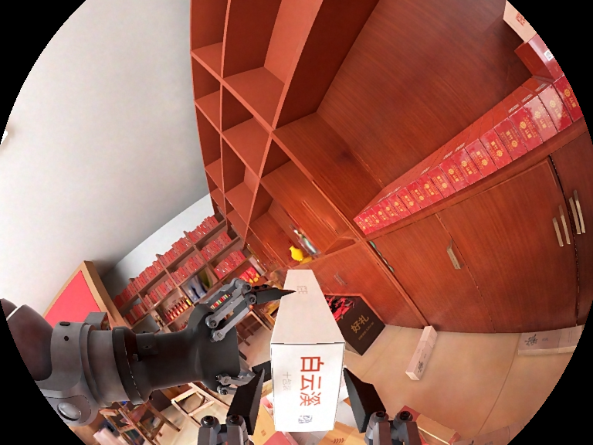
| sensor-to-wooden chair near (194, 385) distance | 132.4 cm. |
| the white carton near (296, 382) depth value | 10.8 cm. |
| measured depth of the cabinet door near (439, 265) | 65.1 cm. |
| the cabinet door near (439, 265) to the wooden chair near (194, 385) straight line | 204.1 cm. |
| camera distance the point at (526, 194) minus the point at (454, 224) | -23.8 cm. |
